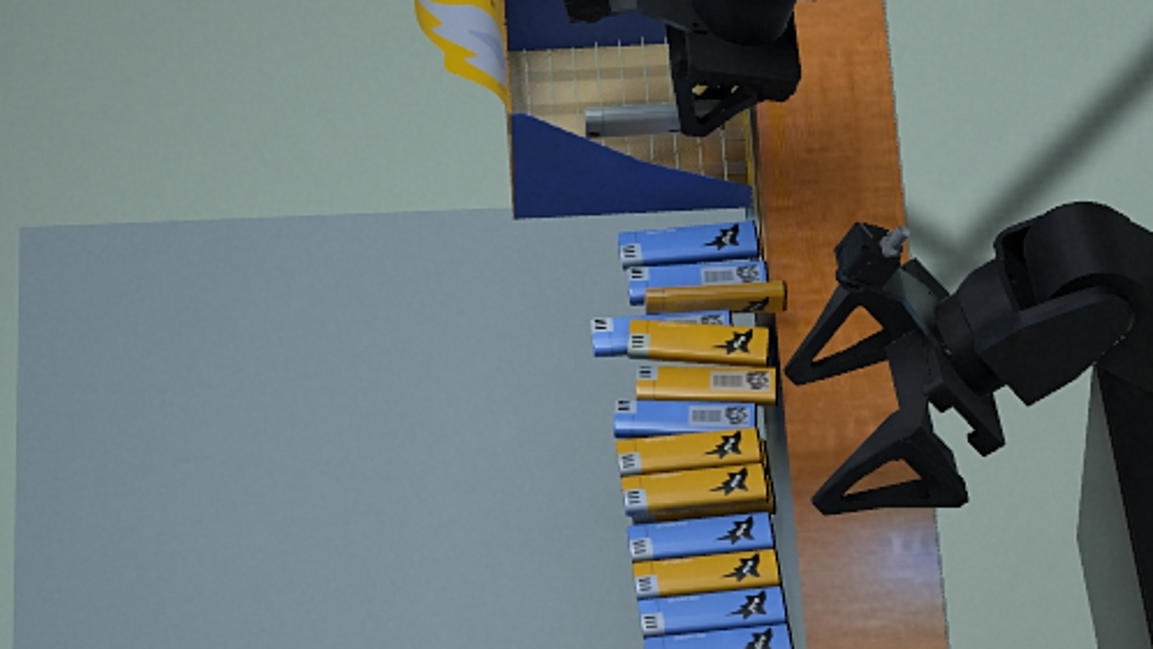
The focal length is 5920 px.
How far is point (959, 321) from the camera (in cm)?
314.7
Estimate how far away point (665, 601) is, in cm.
326.2
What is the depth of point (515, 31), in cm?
350.8
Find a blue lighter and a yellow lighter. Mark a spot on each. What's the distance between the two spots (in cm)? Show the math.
Blue lighter: at (681, 545), depth ~ 328.6 cm
Yellow lighter: at (672, 388), depth ~ 335.4 cm
Offset across the image ~ 8.9 cm
Depth offset = 335.4 - 328.6 = 6.8 cm
Total distance = sqrt(offset across the image**2 + depth offset**2) = sqrt(8.9**2 + 6.8**2) = 11.2 cm
